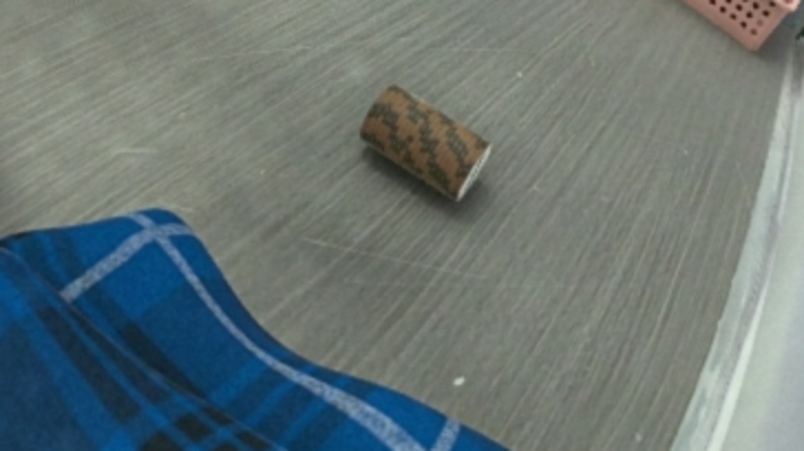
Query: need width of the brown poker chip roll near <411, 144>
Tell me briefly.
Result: 37 millimeters wide.
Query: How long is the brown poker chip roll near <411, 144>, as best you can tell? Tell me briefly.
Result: 70 millimeters, roughly.
